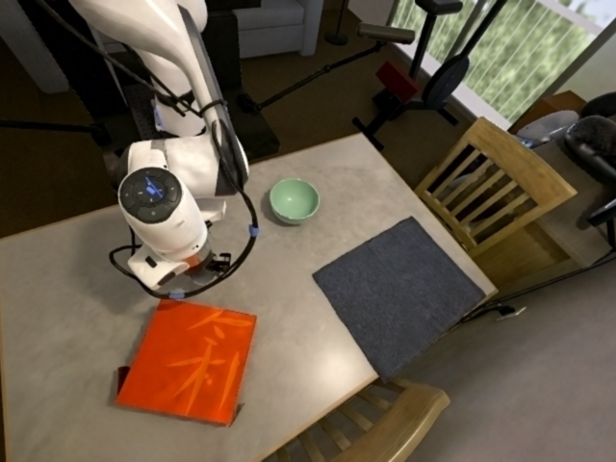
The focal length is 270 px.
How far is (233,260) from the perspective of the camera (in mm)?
758

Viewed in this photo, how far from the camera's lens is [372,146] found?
1.081 m

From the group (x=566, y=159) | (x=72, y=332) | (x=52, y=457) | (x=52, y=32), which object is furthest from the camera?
(x=566, y=159)

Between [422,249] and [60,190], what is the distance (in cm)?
202.9

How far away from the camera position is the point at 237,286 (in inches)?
28.48

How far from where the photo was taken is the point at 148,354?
52.7 centimetres

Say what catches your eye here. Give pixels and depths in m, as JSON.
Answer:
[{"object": "orange box", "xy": [180, 344], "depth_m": 0.545}, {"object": "mint green bowl", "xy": [298, 201], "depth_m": 0.881}, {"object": "dark blue placemat", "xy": [393, 324], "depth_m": 0.732}, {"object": "wooden chair", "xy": [414, 406], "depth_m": 0.551}]

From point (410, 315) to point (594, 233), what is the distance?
86.8 cm

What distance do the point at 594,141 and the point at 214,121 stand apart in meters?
1.538

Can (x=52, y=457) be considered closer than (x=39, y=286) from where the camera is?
Yes

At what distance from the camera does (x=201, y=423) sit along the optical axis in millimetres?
568

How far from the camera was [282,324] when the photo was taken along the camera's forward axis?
2.270 ft

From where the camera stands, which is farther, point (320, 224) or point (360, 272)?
point (320, 224)

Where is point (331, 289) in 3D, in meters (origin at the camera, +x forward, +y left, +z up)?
(0.757, -0.066, -0.166)

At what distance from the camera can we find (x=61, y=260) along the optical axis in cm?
68.8

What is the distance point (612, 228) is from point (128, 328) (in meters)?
1.582

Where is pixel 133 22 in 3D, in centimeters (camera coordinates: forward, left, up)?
(31.8, 20.9, 24.8)

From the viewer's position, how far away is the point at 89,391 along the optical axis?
56.6 centimetres
